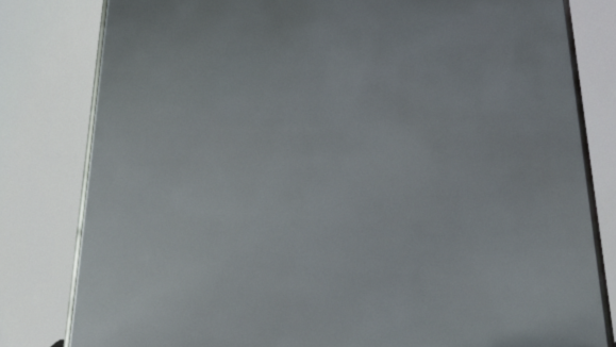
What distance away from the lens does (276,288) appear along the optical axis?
92 mm

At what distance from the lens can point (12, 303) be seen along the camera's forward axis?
0.816 meters

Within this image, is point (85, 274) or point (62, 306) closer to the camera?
point (85, 274)

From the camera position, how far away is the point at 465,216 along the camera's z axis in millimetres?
94

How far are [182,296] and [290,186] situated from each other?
0.021 metres

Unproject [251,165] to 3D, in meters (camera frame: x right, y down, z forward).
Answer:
(-0.008, -0.001, 0.098)

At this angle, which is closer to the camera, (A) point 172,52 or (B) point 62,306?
(A) point 172,52

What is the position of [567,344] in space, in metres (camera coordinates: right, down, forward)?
(0.033, 0.022, 0.089)

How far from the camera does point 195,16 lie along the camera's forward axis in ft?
0.346

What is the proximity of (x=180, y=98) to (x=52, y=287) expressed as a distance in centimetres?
75.9

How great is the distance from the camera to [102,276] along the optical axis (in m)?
0.093

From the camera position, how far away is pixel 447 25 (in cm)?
10.4

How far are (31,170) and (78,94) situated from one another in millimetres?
107

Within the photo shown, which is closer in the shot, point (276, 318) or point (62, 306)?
point (276, 318)

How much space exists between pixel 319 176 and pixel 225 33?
0.027 m

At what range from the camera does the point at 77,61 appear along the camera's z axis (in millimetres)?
751

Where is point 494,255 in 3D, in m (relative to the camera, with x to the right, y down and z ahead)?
(0.025, 0.011, 0.092)

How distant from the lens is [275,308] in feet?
0.299

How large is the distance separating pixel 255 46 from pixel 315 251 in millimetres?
32

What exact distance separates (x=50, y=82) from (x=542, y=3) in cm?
73.5

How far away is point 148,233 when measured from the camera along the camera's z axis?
95 mm
